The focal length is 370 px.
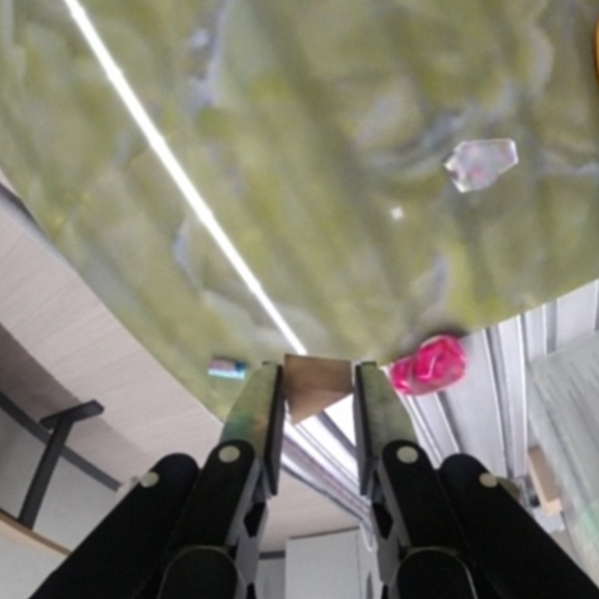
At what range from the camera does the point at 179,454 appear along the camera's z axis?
7.2 centimetres

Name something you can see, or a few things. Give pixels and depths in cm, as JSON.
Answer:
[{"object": "pink rounded blob", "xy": [415, 376], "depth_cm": 18.5}, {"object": "small brown triangular block", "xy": [310, 376], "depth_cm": 10.6}, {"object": "small pale flat slab", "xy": [467, 167], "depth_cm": 12.7}]

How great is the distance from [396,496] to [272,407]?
4.0 centimetres

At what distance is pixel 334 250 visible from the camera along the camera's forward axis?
16.1cm

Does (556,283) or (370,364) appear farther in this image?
(556,283)

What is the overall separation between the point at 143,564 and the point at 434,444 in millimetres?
267

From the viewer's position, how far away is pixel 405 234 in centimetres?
15.5

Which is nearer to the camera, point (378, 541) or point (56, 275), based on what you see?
point (378, 541)

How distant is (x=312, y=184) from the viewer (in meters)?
0.143

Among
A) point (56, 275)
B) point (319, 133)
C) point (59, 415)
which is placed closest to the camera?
point (319, 133)

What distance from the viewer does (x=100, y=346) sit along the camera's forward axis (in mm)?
1269

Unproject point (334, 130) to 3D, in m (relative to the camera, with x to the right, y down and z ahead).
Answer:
(0.013, -0.065, 0.129)

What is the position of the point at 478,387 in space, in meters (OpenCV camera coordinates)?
(0.119, 0.060, 0.219)

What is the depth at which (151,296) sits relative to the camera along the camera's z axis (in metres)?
0.179

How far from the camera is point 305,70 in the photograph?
4.55 inches

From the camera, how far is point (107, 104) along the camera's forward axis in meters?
0.121

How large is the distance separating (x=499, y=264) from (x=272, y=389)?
0.132 metres

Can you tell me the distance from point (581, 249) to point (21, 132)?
11.35 inches
